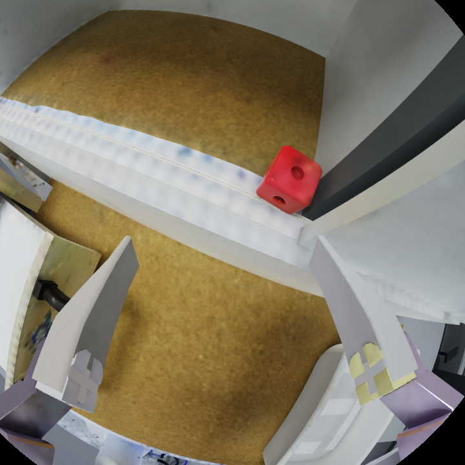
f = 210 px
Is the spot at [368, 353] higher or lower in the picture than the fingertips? The spot at [368, 353] is lower in the picture.
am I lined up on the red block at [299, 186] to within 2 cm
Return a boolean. false
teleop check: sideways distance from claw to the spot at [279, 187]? For the spot at [279, 187]: 3.8 cm right.
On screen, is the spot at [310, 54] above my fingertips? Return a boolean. True.
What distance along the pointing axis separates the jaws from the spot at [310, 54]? Something like 29.9 cm.
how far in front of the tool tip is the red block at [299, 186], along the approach Approx. 5.7 cm.
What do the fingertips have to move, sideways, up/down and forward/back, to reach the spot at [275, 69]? Shift 7.5 cm right, 11.2 cm up and 22.7 cm forward.
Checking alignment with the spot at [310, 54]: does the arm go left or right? Right.
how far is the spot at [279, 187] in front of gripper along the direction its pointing 5.6 cm forward.
